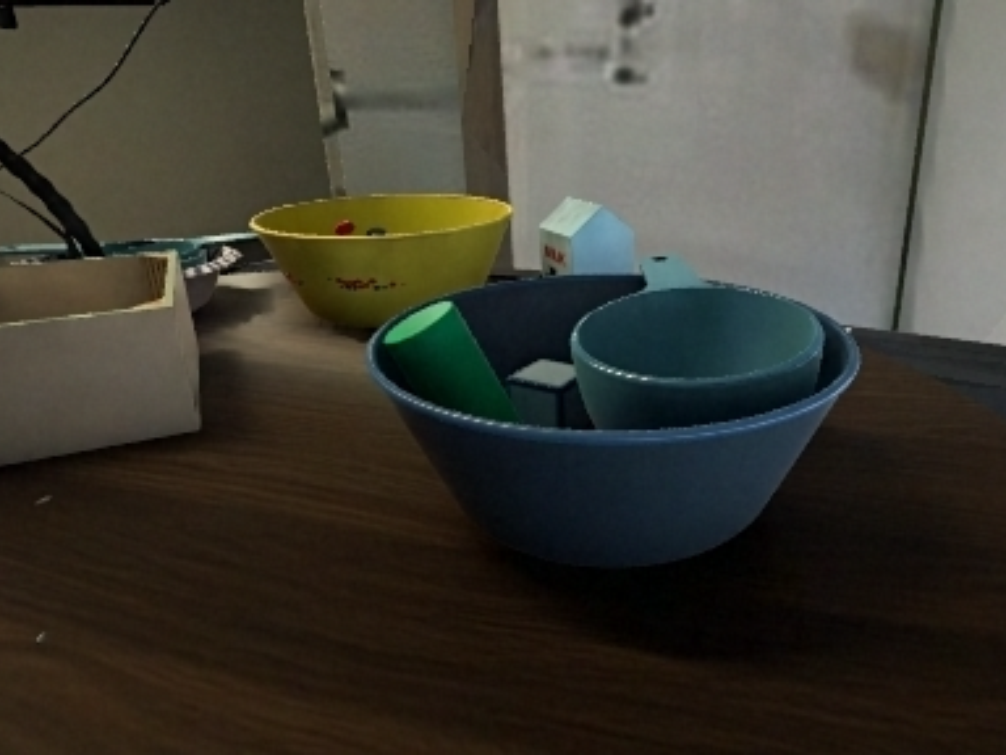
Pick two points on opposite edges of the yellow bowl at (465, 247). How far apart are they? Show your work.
Physical size ≈ 14.0 cm
Edge pixels: (275, 260), (495, 260)
Size in pixels = 495 - 275 = 220 px
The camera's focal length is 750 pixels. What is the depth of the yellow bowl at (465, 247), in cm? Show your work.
Depth = focal length × physical size / size in pixels = 750 × 14.0 / 220 = 47.7 cm
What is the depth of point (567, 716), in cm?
19.6
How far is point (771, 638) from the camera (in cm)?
22.3
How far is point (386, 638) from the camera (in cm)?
22.4
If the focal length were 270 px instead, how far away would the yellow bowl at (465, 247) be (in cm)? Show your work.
Depth = focal length × physical size / size in pixels = 270 × 14.0 / 220 = 17.2 cm
